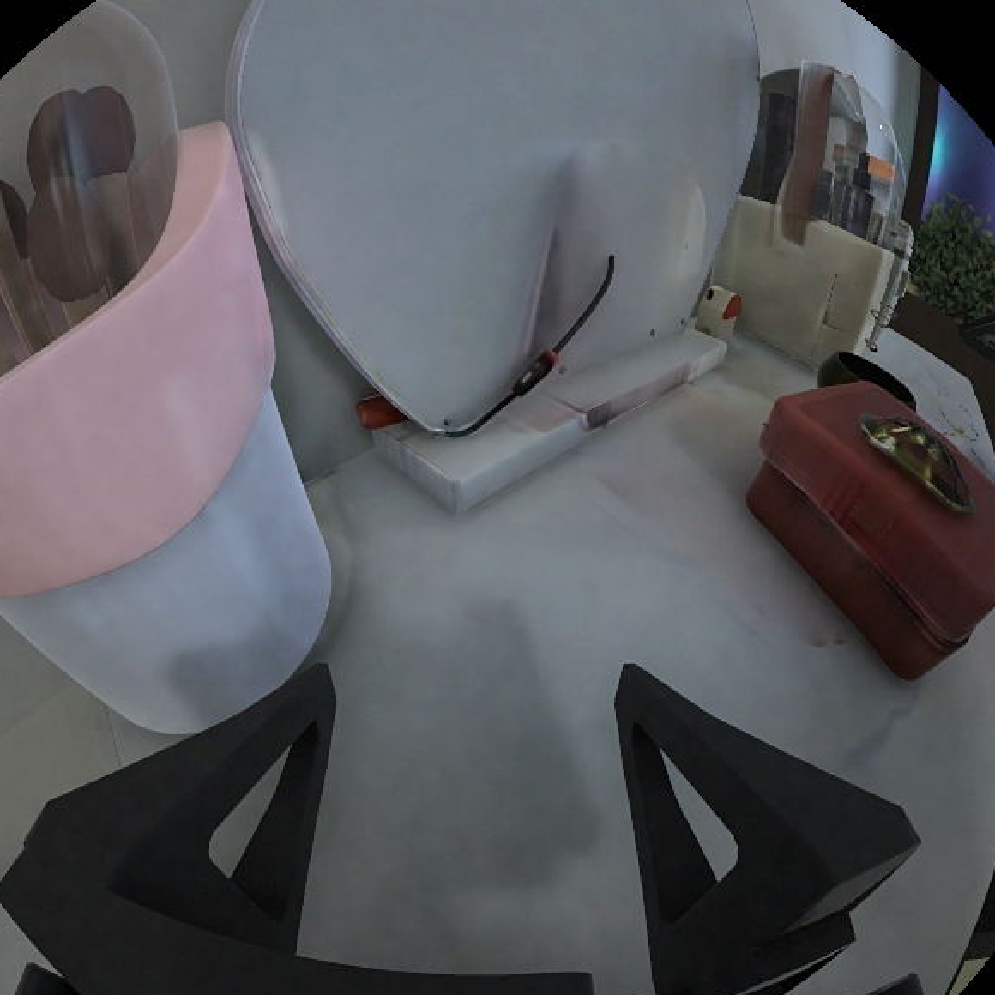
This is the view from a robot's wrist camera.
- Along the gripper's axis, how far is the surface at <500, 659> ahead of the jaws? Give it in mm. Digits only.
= 48
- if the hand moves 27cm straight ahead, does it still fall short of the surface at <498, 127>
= no
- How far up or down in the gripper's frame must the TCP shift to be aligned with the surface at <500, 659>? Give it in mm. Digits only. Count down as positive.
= 32
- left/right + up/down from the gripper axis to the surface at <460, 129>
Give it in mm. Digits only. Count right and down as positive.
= (-7, -169)
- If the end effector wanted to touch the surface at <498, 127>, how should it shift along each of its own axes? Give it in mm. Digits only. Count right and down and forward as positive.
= (9, -176, 115)
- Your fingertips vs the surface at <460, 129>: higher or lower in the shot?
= lower
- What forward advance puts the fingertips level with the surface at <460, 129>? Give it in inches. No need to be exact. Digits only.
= 4
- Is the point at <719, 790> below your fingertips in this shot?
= yes
